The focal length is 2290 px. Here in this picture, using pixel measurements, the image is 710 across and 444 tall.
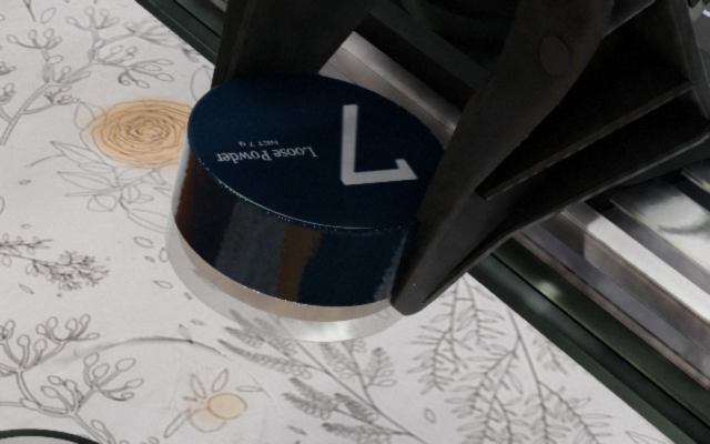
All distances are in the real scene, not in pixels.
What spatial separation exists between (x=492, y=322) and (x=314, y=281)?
184 mm

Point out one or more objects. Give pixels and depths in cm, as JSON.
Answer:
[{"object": "dark round container", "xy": [205, 285], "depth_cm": 48.6}]

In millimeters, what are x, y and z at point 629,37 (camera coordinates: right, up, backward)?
(58, 39, -482)

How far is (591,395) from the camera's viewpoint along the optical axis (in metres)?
0.63

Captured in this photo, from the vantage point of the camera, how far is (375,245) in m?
0.47

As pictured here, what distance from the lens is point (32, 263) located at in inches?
26.16

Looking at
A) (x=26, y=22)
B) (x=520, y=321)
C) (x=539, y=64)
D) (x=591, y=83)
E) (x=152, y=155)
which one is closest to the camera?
(x=539, y=64)

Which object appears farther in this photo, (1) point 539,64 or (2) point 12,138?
(2) point 12,138

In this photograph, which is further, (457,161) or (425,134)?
(425,134)

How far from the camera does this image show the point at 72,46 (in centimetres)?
76.7

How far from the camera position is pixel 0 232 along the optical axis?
2.219 ft

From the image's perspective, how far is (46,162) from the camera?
708mm

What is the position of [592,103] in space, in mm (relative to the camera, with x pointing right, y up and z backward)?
(50, 25, -479)

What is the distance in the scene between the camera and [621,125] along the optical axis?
0.48m

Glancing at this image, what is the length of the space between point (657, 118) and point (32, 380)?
20.7cm

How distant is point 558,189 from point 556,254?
0.729 feet

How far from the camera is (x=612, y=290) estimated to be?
0.70 m

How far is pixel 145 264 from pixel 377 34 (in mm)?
155
